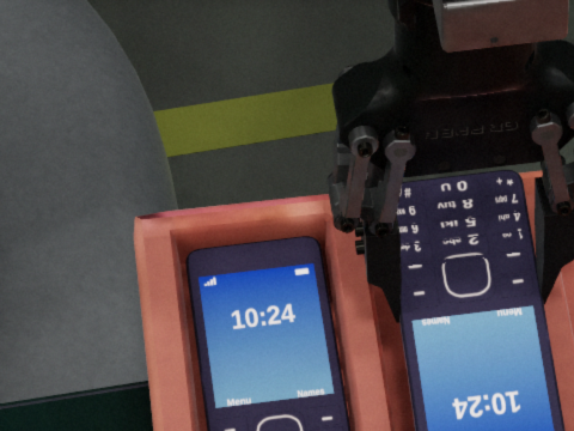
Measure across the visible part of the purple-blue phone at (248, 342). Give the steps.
Real size ≈ 5.5 cm
Opposite edges: (196, 349), (334, 331)
Size in pixels = √((334 - 196)² + (349 - 331)²) = 139 px
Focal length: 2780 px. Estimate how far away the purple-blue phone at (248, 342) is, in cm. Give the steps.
Distance from the camera = focal length · real size / size in pixels = 2780 · 5.5 / 139 = 110.0 cm
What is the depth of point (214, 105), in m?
2.082
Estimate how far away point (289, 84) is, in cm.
209.4
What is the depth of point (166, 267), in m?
1.105
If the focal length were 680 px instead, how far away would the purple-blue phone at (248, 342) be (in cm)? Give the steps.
Distance from the camera = focal length · real size / size in pixels = 680 · 5.5 / 139 = 26.9 cm
